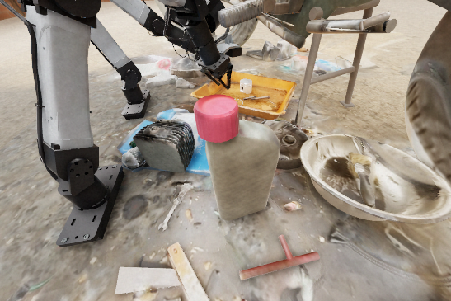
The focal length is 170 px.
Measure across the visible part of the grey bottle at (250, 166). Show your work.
Actual size ≈ 10.4 cm
Opposite edges: (211, 175), (277, 161)
Size in pixels = √((277 − 211)² + (175 − 161)²) = 67 px
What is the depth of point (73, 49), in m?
0.259
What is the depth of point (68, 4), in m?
0.226
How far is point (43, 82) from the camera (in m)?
0.257
